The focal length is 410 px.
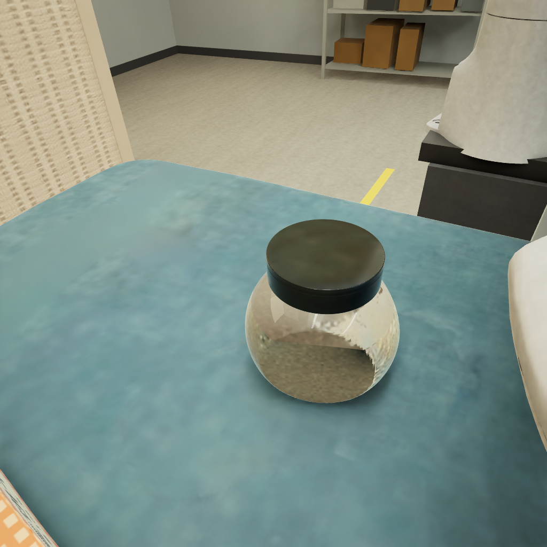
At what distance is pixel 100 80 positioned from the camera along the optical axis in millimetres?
845

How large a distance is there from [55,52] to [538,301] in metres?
0.914

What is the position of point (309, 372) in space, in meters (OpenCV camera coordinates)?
(0.021, 0.057, 0.236)

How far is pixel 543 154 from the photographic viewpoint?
465 millimetres

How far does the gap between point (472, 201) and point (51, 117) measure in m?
0.766

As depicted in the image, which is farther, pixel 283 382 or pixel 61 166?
pixel 61 166

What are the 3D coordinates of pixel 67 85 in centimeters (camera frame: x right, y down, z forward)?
(-40.3, -36.8, 79.4)

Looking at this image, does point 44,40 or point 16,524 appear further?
point 44,40

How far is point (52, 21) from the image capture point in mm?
734

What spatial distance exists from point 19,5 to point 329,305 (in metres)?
0.810

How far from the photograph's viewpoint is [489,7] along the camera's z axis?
43.4cm

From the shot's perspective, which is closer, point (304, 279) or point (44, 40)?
point (304, 279)

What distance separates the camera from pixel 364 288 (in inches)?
8.03

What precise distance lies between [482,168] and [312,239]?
368 mm

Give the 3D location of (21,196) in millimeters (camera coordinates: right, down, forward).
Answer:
(-489, -149, 788)

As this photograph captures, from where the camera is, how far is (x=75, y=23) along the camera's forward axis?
769mm

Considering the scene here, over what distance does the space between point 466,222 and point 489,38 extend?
21.1 cm

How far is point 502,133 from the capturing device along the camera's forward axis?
46.0 centimetres

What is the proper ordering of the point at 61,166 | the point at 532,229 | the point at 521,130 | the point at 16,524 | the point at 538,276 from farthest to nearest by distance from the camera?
the point at 61,166, the point at 532,229, the point at 521,130, the point at 16,524, the point at 538,276

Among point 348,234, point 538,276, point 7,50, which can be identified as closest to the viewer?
point 538,276

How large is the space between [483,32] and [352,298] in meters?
0.416

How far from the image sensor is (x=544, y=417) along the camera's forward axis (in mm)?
76

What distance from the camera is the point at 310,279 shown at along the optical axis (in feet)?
0.671
